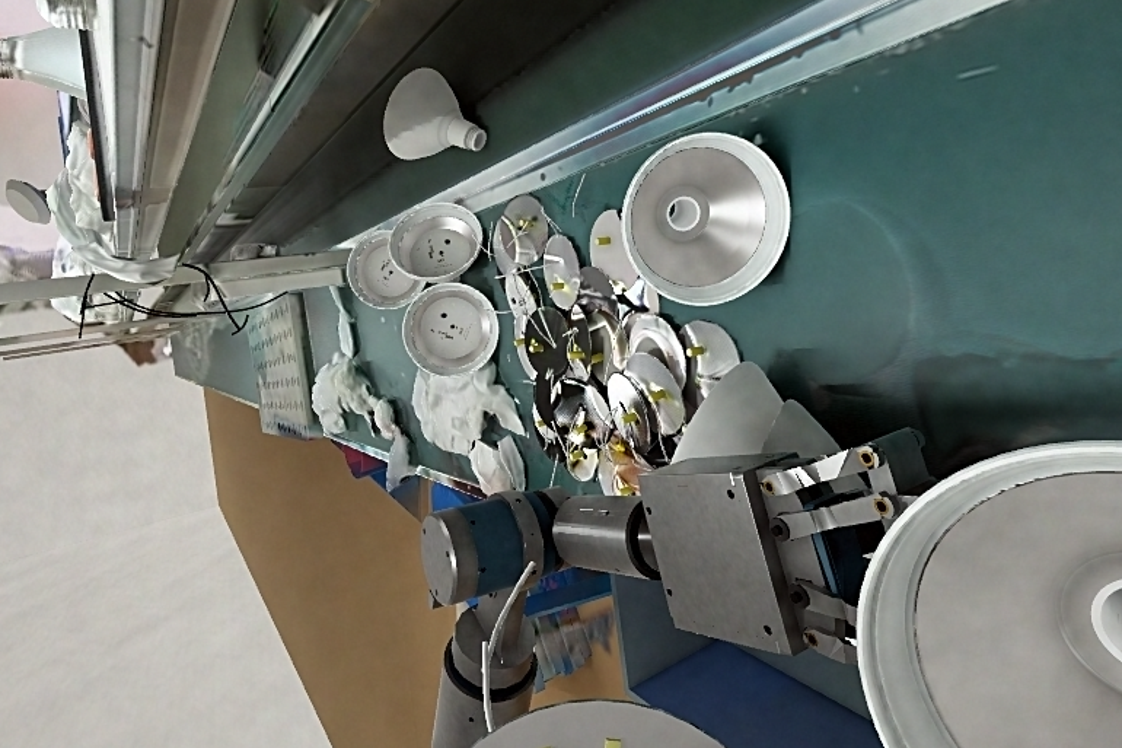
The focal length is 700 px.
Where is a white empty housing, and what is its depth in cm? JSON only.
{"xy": [716, 199], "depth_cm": 52.3}
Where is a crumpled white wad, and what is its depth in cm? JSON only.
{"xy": [344, 384], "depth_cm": 131.6}
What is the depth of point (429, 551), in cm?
47.5
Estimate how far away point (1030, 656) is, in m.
0.194
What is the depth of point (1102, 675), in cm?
19.1
